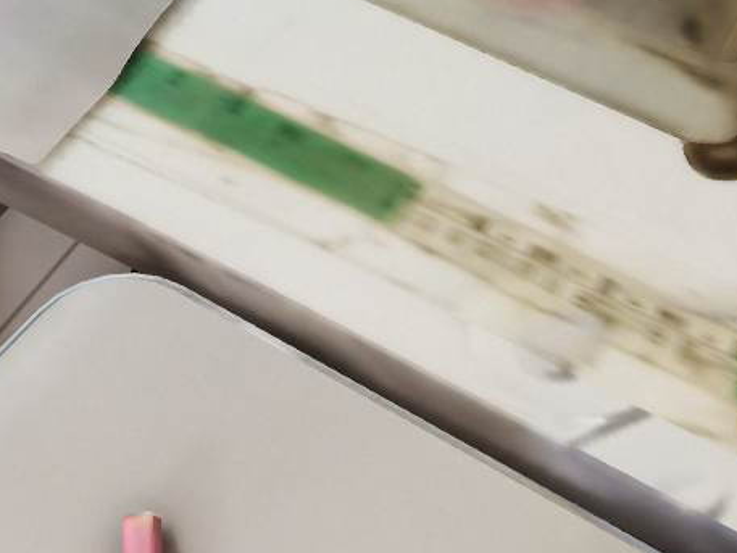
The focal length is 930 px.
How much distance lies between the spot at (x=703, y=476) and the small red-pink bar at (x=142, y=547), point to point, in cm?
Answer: 13.4 cm
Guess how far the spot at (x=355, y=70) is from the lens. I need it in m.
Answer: 0.286 m
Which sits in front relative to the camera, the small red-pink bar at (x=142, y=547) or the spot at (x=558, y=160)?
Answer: the small red-pink bar at (x=142, y=547)
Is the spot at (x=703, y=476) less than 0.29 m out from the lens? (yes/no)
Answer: yes
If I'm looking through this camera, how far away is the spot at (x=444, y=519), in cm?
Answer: 22.9 cm
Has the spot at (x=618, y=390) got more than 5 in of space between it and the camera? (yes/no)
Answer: yes
